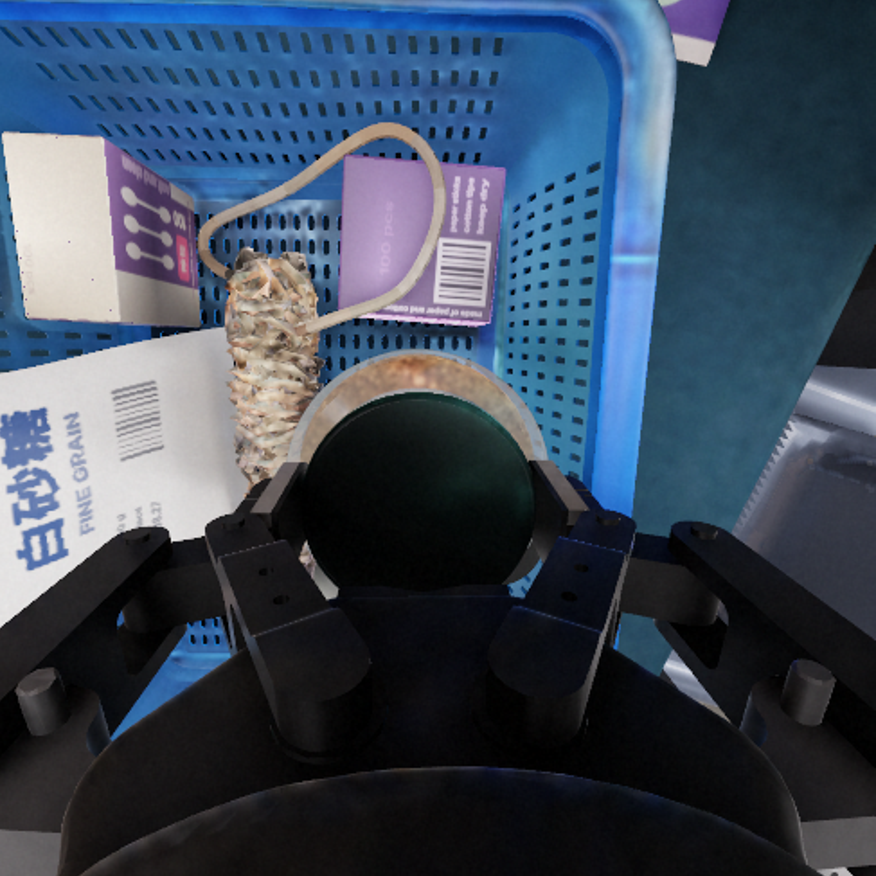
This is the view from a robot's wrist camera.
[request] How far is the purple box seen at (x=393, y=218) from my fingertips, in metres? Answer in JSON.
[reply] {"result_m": 0.126}
